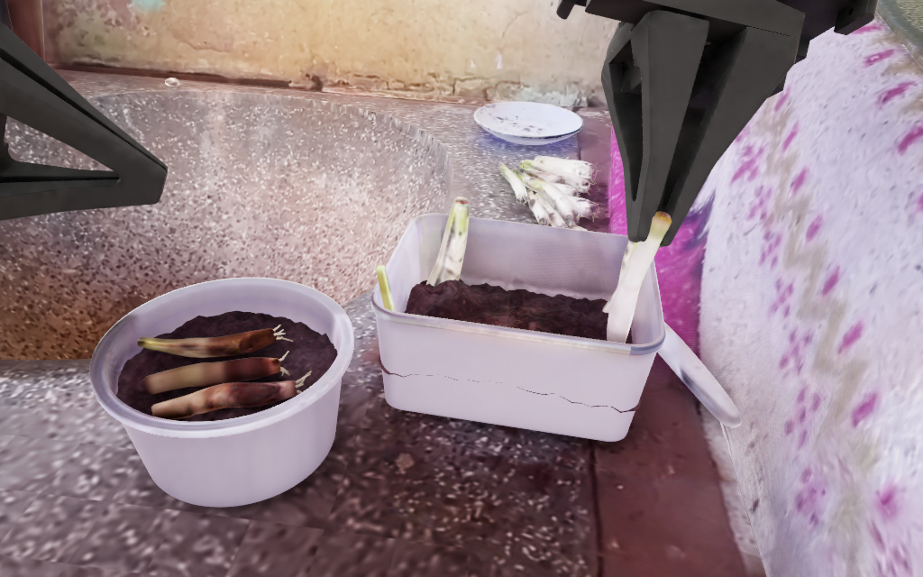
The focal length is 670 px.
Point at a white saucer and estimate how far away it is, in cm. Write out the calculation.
Location: (536, 115)
Opposite edges: (477, 123), (583, 123)
Size in the image = 583 − 477 = 106 px
True size ≈ 10.5 cm
Depth = focal length × true size / size in the image = 670 × 10.5 / 106 = 66.4 cm
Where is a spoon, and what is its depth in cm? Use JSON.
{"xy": [670, 354], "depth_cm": 34.9}
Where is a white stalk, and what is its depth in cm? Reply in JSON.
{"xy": [629, 289], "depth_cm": 27.0}
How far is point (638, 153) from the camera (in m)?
0.27
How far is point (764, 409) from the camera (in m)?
0.32
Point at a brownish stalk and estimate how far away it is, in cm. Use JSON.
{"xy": [246, 370], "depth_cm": 27.2}
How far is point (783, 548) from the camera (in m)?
0.28
